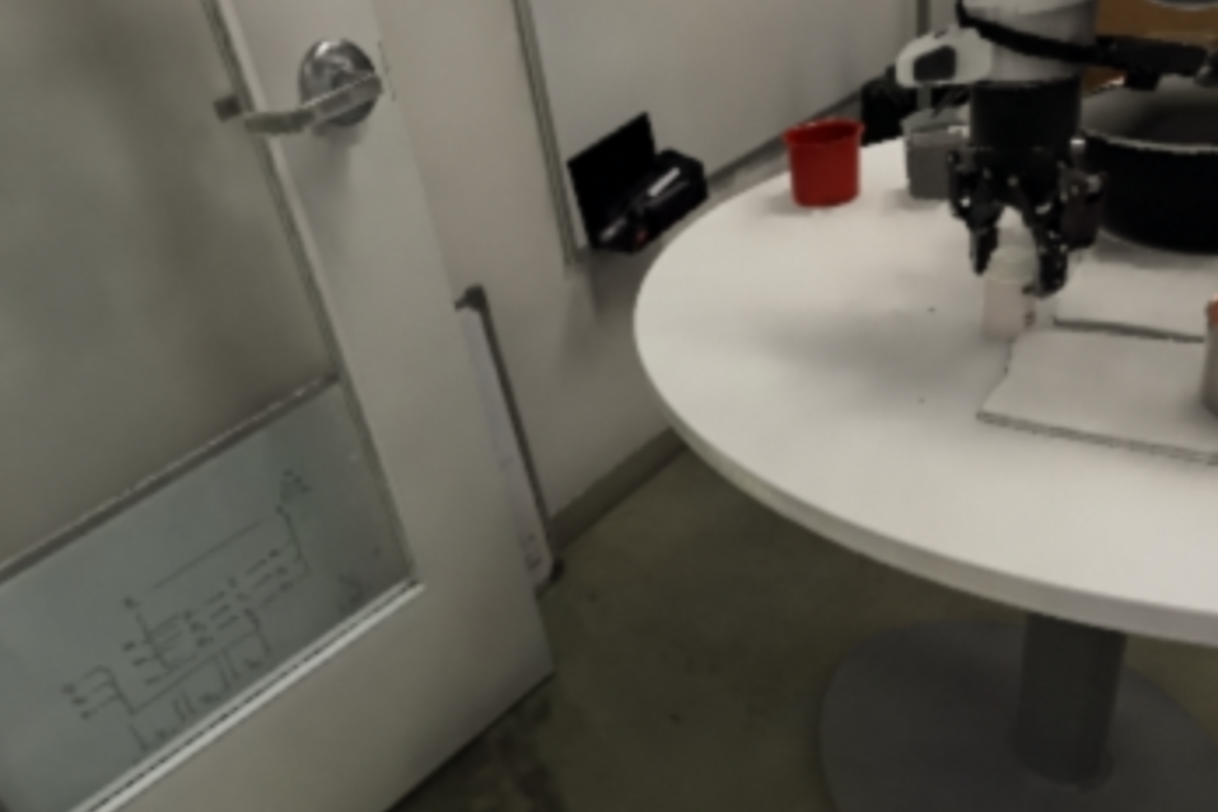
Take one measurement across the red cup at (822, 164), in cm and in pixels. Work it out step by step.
Physical span ~ 7.7 cm
Edge pixels: (791, 168), (860, 160)
Apparent span = sqrt((860 - 791)**2 + (168 - 160)**2) = 69 px
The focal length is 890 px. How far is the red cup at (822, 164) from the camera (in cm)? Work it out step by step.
Distance from the camera = focal length * physical span / apparent span = 890 * 7.7 / 69 = 99.3 cm
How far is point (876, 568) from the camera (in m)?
1.483
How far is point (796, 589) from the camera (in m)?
1.481
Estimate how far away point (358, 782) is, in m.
1.240
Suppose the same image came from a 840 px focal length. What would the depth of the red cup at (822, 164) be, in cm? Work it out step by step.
Distance from the camera = focal length * physical span / apparent span = 840 * 7.7 / 69 = 93.7 cm
